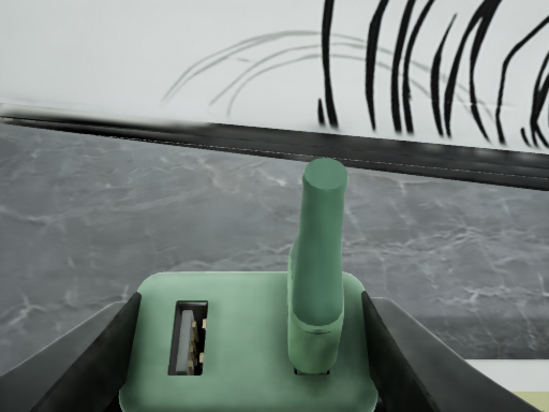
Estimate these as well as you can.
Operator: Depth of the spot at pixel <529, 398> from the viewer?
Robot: about 172 millimeters
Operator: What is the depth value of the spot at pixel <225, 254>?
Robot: about 242 millimeters
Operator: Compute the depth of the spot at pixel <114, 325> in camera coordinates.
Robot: about 80 millimeters
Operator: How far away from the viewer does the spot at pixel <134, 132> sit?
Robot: about 326 millimeters
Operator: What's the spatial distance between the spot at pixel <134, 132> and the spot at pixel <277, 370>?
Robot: about 261 millimeters
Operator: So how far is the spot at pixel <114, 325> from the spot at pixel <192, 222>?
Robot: about 173 millimeters
